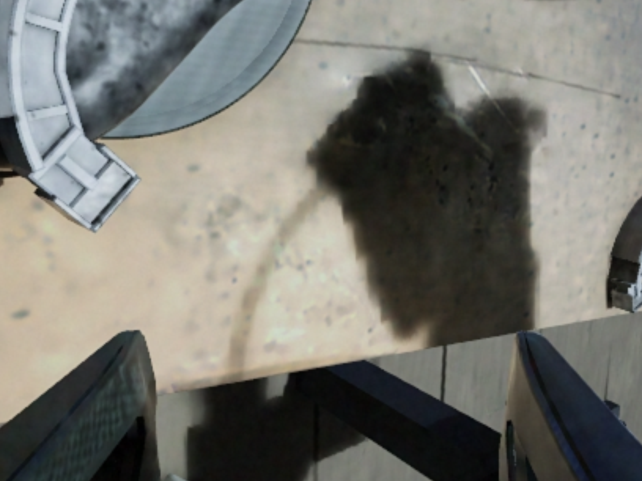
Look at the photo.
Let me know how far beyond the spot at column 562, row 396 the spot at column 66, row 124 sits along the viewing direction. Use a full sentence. With the spot at column 562, row 396 set to zero depth, the spot at column 66, row 124 sits at 115 mm.
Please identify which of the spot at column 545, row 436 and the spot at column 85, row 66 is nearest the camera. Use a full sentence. When the spot at column 545, row 436 and the spot at column 85, row 66 are compared by distance to the camera, the closer is the spot at column 545, row 436.
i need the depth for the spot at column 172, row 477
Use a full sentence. The depth of the spot at column 172, row 477 is 660 mm.
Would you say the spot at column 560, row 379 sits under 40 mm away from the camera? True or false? false
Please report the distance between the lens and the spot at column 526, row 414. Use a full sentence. The distance between the lens and the spot at column 526, row 414 is 90 mm.
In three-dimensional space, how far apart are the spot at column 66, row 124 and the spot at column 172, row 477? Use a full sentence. In the real scene, the spot at column 66, row 124 and the spot at column 172, row 477 are separated by 520 mm, point to point.
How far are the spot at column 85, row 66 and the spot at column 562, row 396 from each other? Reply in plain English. Straight-line distance, the spot at column 85, row 66 to the spot at column 562, row 396: 181 mm.
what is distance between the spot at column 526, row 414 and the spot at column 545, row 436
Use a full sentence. The Euclidean distance from the spot at column 526, row 414 to the spot at column 545, row 436 measures 9 mm.
